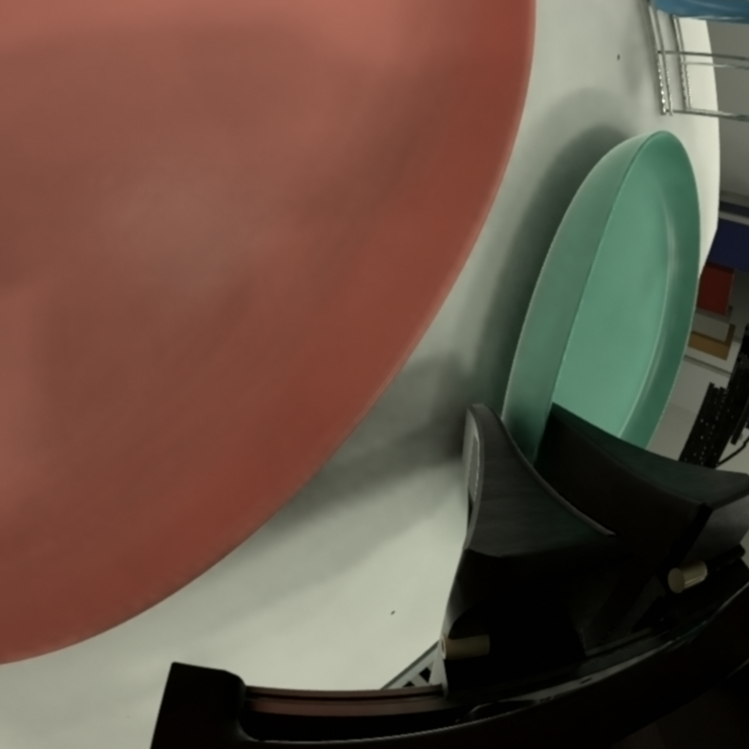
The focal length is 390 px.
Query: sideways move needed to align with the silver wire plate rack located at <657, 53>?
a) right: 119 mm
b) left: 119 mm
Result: a
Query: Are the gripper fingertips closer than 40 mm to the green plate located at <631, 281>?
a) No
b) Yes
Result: a
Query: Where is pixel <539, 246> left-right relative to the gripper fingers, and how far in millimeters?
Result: right: 11 mm
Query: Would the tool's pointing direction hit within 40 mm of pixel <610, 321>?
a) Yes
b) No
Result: b
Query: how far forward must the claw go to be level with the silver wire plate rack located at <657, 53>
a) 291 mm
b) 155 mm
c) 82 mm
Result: c
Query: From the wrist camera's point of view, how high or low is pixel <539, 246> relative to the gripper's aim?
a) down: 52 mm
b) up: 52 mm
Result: b
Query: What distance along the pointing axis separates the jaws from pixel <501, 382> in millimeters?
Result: 8 mm
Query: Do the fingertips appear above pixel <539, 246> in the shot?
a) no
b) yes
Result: a
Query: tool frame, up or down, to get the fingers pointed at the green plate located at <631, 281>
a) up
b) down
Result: a
